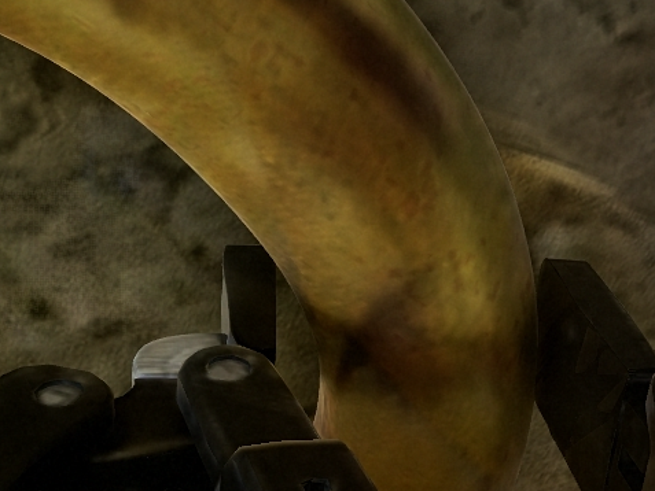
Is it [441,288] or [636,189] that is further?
[636,189]

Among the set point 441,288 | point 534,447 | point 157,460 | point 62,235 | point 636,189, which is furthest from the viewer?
point 534,447

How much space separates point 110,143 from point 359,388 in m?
0.052

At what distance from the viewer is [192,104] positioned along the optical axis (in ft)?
0.435

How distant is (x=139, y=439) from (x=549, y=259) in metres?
0.075

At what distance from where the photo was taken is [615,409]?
14.4 cm

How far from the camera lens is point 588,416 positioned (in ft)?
0.499

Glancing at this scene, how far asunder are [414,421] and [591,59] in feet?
0.215

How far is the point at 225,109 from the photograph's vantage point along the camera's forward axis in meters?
0.132

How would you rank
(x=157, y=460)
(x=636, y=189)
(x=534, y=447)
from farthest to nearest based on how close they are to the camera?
(x=534, y=447)
(x=636, y=189)
(x=157, y=460)

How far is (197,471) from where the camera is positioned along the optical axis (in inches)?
4.86

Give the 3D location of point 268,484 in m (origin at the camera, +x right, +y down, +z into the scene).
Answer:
(-0.005, 0.022, 0.100)

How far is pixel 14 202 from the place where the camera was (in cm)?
16.6

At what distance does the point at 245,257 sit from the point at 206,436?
0.169ft

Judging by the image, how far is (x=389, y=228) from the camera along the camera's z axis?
0.466 ft

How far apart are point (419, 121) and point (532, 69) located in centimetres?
4.6

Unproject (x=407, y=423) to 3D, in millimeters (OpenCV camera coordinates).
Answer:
(12, 26, 162)

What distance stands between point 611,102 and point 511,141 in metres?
0.018

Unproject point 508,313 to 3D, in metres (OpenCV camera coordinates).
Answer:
(0.026, 0.010, 0.159)

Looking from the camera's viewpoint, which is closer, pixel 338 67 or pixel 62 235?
pixel 338 67

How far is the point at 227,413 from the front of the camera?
0.385 feet

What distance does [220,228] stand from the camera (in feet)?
0.583
